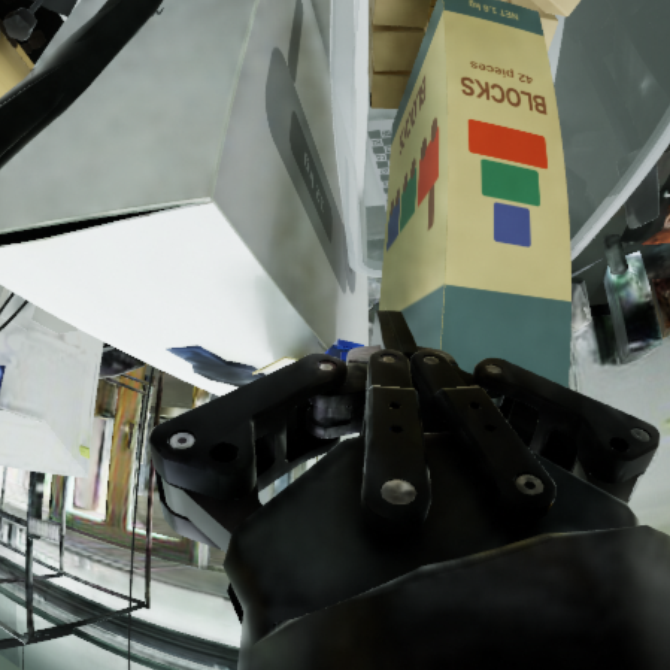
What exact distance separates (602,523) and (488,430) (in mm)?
33

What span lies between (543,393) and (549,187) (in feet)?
0.63

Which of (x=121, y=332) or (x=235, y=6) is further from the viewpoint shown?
(x=121, y=332)

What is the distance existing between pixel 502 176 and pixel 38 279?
1.034 ft

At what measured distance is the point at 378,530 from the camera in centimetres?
7.1

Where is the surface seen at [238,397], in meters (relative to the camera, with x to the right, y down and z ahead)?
(-0.023, 0.015, 0.103)

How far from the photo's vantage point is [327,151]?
0.48 meters

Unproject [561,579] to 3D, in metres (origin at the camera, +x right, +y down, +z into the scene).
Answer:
(0.022, 0.025, 0.036)

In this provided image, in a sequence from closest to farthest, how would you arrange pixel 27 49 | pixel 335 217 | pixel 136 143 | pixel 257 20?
pixel 136 143 → pixel 257 20 → pixel 335 217 → pixel 27 49

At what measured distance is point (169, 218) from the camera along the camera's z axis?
19.9cm

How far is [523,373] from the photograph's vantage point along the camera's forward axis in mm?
121

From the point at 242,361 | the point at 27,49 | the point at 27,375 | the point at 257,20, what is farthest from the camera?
the point at 27,49

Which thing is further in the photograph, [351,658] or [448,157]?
[448,157]

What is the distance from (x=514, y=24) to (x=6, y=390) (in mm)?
843

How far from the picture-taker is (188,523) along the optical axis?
0.09m

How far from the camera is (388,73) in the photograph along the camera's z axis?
0.41 metres

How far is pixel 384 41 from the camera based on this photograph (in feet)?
1.20

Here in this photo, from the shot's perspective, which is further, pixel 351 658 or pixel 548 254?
pixel 548 254

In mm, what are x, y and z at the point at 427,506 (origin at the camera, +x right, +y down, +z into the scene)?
(16, 30, 72)

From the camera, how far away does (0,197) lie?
0.745 feet

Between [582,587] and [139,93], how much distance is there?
0.30 metres

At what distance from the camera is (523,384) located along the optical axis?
0.12m

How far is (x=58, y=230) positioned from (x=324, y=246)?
269 millimetres
